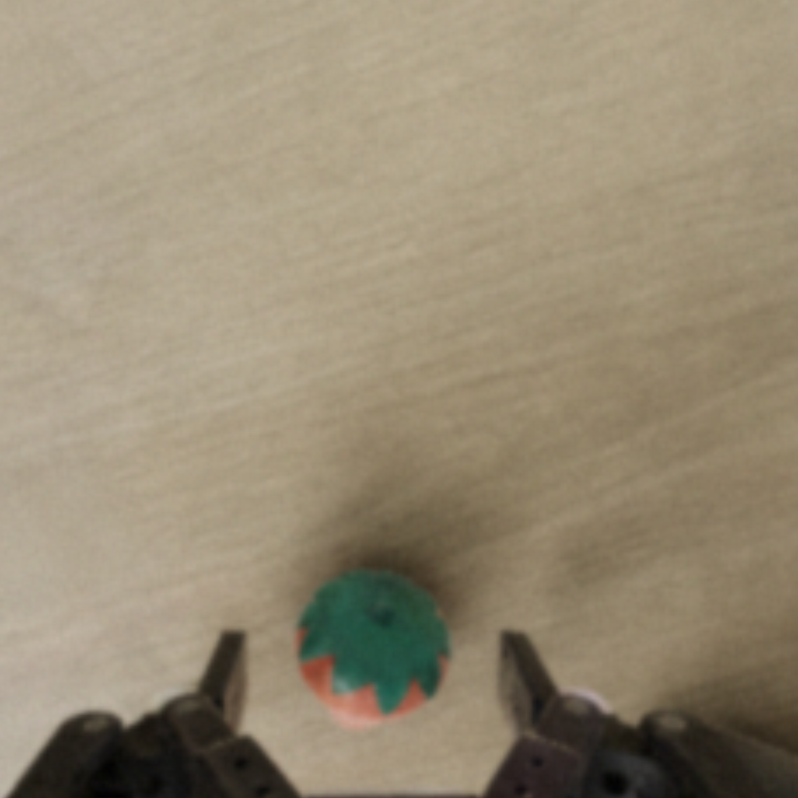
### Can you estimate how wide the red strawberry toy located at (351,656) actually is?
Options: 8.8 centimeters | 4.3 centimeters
4.3 centimeters

